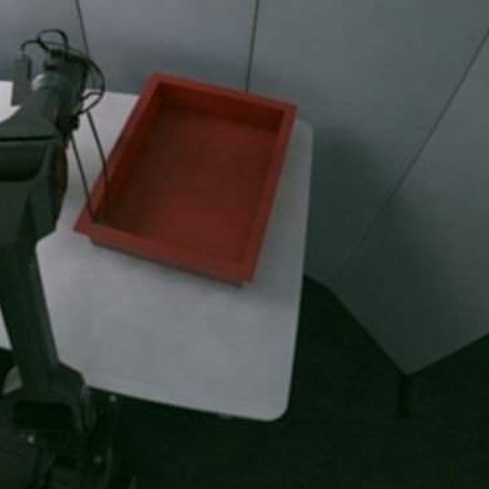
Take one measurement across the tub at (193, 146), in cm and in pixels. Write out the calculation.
True span ≈ 29.9 cm
Edge pixels: (108, 153), (273, 198)
Apparent span = sqrt((273 - 108)^2 + (198 - 153)^2) = 171 px
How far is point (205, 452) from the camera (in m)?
1.297
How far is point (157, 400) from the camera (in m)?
0.684
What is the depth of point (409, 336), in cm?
129.0
